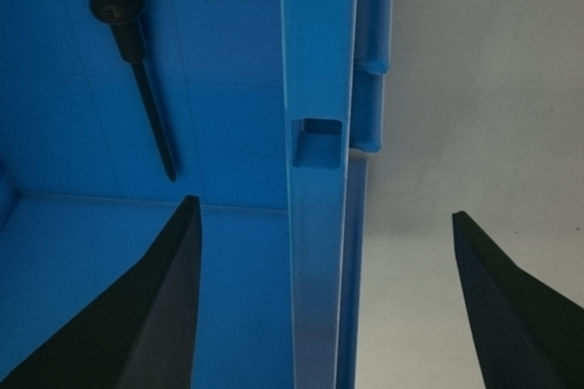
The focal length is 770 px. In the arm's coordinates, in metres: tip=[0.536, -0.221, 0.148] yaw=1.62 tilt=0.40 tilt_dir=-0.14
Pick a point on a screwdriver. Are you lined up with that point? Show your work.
Screwdriver: at (110, 11)
Spot straight below the gripper: (347, 19)
Error right in the picture ≈ -0.065 m
Error up in the picture ≈ 0.015 m
Picture right, in the arm's axes = (cos(yaw), sin(yaw)) = (cos(1.62), sin(1.62)) = (-0.049, 0.999)
Picture up, in the arm's axes = (-sin(yaw), cos(yaw)) = (-0.999, -0.049)
Move = error right × picture right + error up × picture up = -0.065 × (-0.049, 0.999) + 0.015 × (-0.999, -0.049) = (-0.012, -0.066) m
Goal = tip + move = (0.536, -0.221) + (-0.012, -0.066) = (0.524, -0.287) m
Length of the move = √((-0.012)² + (-0.066)²) = 0.067 m
Lined up (within 0.02 m)? 0.067 ≥ 0.02, so no
